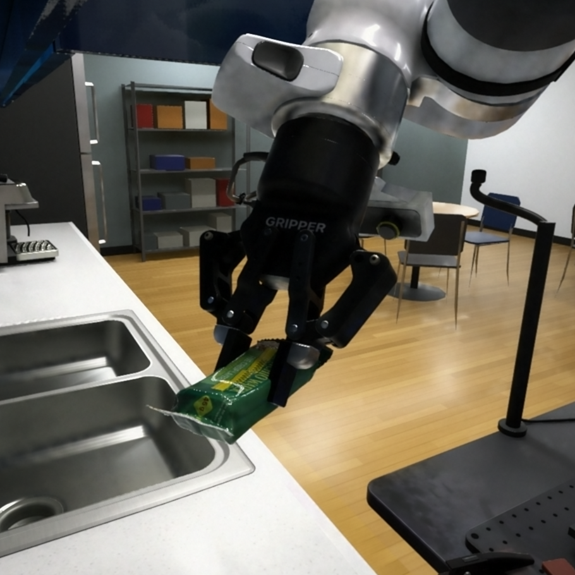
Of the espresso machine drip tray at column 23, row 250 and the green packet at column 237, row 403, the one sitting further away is the espresso machine drip tray.
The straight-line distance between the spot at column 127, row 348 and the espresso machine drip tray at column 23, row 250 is eighty-seven centimetres.
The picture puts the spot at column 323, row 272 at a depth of thirty-two centimetres.
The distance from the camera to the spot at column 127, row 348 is one hundred thirty-six centimetres.
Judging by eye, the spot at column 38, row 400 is one hundred centimetres from the camera.
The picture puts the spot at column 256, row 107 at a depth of thirty-five centimetres.
